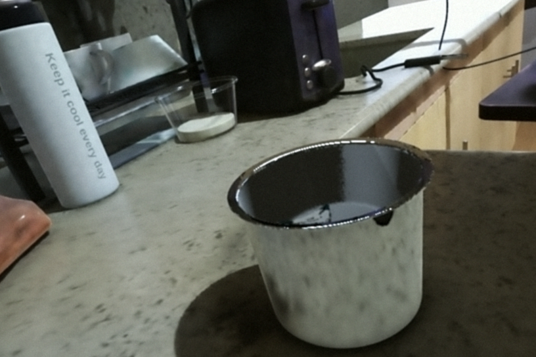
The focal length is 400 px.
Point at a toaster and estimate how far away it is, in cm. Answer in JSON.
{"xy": [258, 48], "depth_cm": 59.9}
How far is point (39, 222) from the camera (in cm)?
39.7
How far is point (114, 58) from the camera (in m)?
0.66
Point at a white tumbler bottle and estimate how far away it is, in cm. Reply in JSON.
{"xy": [56, 110], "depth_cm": 42.6}
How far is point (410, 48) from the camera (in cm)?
90.9
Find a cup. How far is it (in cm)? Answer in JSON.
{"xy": [350, 246], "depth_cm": 16.8}
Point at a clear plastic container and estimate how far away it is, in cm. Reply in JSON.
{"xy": [209, 114], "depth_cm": 58.5}
